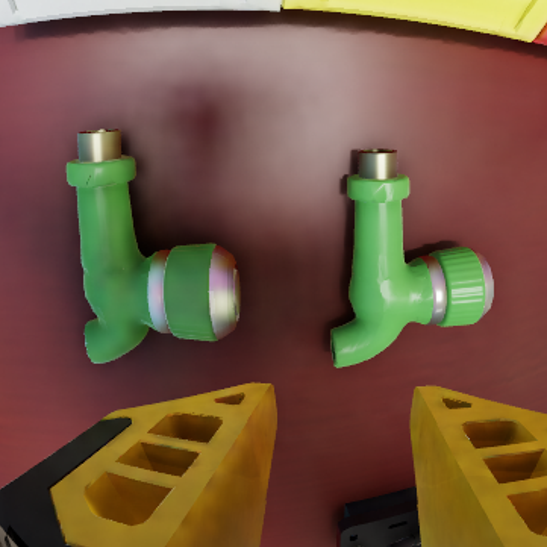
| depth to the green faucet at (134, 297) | 17.0 centimeters |
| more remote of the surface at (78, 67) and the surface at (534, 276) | the surface at (534, 276) |
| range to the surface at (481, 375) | 25.8 centimeters |
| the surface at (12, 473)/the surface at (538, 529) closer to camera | the surface at (538, 529) |
